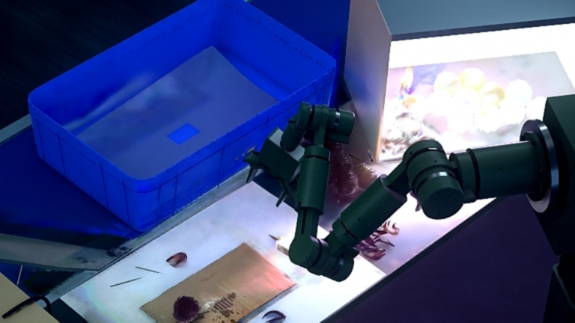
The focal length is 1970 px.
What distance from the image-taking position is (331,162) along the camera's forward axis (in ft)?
15.257

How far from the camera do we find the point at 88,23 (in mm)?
5087

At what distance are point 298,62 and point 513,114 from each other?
54.1 cm

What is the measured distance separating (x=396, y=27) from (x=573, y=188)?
72.1 centimetres

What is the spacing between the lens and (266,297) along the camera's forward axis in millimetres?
4363

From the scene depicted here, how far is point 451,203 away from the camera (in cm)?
393.5

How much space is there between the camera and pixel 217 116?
15.872 ft

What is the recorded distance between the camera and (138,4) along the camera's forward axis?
16.927 ft

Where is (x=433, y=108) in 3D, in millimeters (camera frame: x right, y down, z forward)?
(355, -130, 4810)

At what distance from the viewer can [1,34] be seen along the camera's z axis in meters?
5.035

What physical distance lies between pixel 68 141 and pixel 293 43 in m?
0.651

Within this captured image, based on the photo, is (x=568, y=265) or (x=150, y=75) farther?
(x=150, y=75)

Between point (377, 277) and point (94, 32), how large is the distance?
1.105 meters

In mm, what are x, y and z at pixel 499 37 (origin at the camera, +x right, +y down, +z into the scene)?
(537, -315, 4995)

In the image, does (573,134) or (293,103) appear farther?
(293,103)

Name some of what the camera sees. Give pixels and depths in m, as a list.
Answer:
- dark cord (38, 296): 4.054 m

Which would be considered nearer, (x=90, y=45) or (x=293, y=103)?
(x=293, y=103)

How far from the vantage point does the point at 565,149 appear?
3954mm
